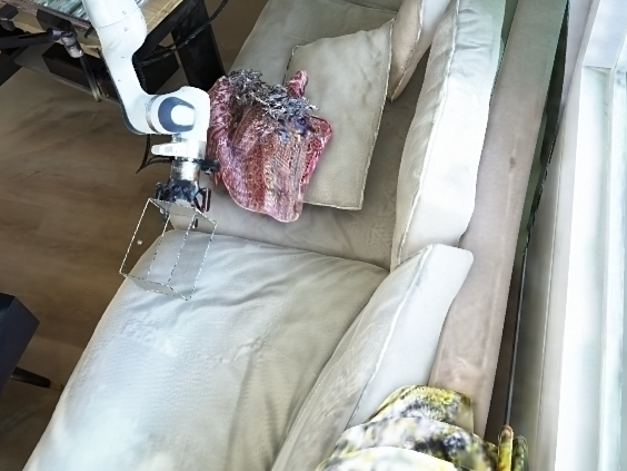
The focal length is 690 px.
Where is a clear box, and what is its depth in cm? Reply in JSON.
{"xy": [165, 233], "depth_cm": 162.3}
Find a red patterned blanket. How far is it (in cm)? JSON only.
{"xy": [252, 153], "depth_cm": 176.9}
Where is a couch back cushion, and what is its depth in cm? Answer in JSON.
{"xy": [419, 206], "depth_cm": 132.8}
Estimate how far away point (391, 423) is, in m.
1.151
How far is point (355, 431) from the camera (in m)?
1.178
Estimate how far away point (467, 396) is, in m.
1.145
